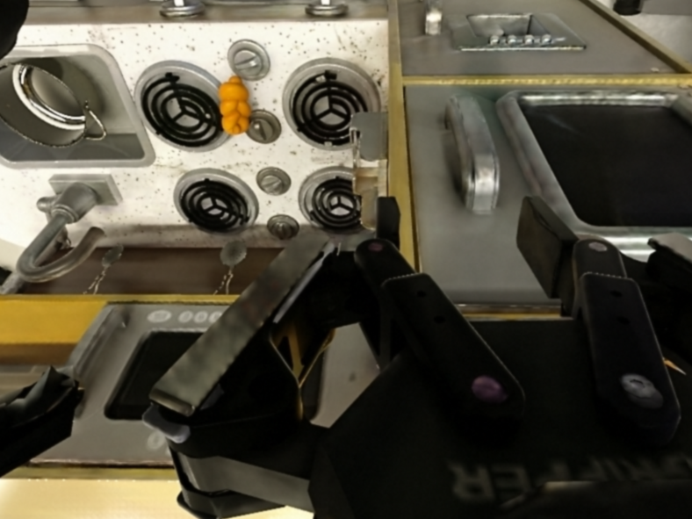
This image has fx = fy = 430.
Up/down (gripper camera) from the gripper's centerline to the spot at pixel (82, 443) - down
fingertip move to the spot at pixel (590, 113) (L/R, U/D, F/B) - 12.9 cm right / 0.2 cm up / 17.0 cm forward
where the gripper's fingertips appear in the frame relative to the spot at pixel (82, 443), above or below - above
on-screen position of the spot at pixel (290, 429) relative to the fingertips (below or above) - below
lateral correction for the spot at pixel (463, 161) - right
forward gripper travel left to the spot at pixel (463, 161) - 7.5 cm
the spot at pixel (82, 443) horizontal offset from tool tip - 28.1 cm left
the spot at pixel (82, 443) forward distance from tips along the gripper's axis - 9.0 cm
